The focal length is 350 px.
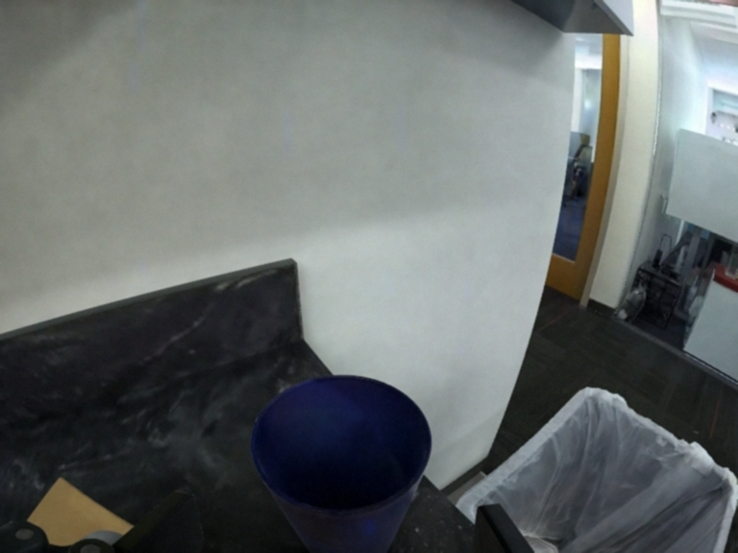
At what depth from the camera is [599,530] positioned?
1.480ft

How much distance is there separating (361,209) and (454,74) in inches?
8.78

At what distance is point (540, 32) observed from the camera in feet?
1.498

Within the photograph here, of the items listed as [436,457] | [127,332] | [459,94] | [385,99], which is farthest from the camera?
[436,457]

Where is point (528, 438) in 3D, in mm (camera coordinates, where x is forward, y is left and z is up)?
(1210, -646, -654)

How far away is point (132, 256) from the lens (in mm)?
276

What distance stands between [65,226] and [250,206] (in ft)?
0.604

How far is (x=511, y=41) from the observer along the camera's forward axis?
43.0 cm

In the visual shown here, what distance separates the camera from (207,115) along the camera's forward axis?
269 millimetres

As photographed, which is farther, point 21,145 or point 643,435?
point 643,435

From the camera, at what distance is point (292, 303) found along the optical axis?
0.379 meters

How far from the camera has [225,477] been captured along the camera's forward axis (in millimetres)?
230

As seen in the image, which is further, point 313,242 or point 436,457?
point 436,457

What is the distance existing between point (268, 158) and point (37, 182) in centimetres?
22.6

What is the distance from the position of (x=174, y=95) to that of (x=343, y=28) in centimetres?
18.4

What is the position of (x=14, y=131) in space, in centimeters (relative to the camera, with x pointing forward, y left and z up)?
(16.7, 29.9, 12.3)

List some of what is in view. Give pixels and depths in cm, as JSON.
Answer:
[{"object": "dark blue cup", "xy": [365, 440], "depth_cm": 19.7}]

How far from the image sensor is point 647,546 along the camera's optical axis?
37.3 centimetres
